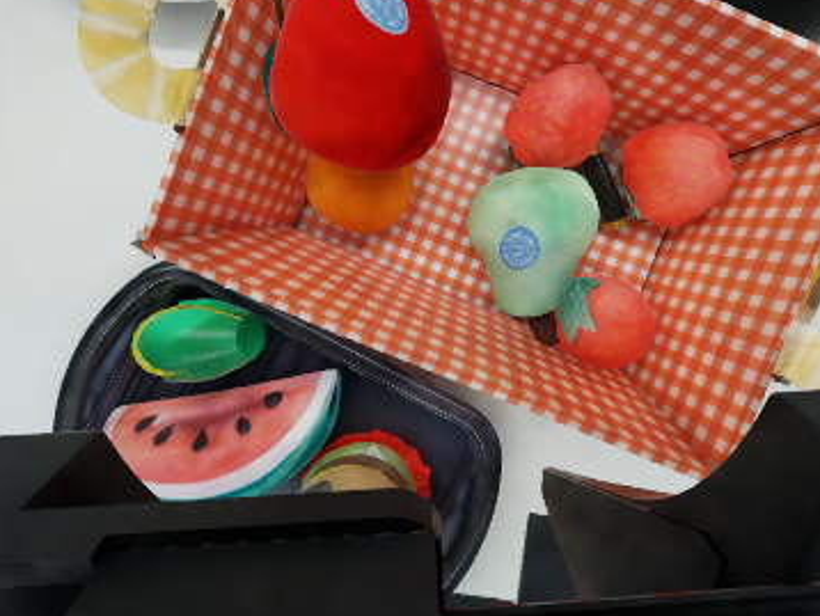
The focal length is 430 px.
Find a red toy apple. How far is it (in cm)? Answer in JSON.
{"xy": [365, 65], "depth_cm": 14.9}
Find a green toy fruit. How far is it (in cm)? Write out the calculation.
Position in the image: (530, 280)
Endpoints: (501, 310), (551, 167)
Size in pixels = √((551 - 501)² + (310 - 167)²) = 151 px
True size ≈ 8.0 cm
Depth = focal length · true size / size in pixels = 430 · 8.0 / 151 = 22.8 cm
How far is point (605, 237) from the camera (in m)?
0.26
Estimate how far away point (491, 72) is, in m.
0.25
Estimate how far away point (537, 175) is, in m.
0.21
